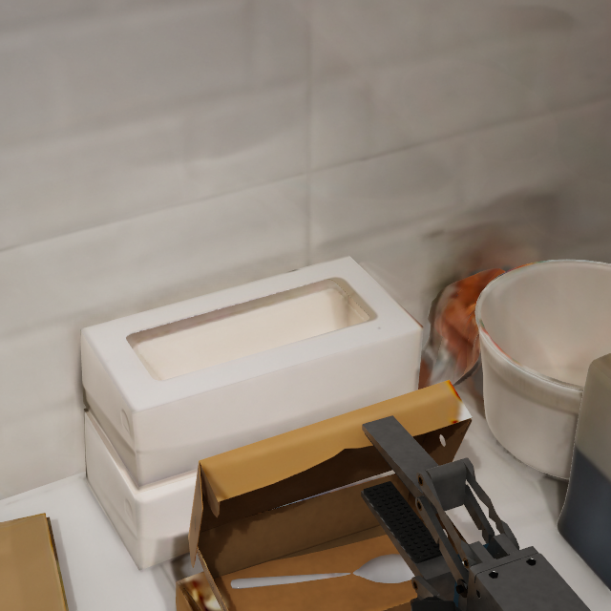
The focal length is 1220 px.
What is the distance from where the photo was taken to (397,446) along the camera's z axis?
0.740 meters

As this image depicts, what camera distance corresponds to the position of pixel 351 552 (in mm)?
930

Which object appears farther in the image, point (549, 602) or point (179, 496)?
point (179, 496)

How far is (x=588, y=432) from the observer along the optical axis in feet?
3.055

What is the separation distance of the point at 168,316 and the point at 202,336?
0.186ft

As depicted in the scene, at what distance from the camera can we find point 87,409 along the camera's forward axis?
1015 mm

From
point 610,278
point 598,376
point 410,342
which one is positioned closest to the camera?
point 598,376

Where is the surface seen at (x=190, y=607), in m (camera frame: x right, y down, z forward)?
(-0.083, 0.219, 0.886)

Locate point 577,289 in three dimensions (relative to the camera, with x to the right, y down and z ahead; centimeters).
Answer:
(25.4, -1.5, 114.0)

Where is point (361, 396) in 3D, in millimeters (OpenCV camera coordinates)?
(45, 74, 993)

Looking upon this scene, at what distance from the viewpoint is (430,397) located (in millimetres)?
835

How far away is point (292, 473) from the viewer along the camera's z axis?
0.785 metres

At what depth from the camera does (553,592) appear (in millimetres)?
623

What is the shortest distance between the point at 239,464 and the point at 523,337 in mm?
448

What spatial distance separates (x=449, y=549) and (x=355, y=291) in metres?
0.375

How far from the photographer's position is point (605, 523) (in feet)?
3.104

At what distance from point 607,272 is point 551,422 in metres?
0.185

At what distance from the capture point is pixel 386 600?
2.908 feet

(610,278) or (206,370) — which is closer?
(206,370)

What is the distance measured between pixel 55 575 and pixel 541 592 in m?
0.440

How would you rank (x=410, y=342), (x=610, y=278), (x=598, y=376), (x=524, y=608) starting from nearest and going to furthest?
(x=524, y=608)
(x=598, y=376)
(x=410, y=342)
(x=610, y=278)

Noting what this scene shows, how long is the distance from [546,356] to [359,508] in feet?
1.050

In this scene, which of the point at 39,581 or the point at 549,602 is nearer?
the point at 549,602
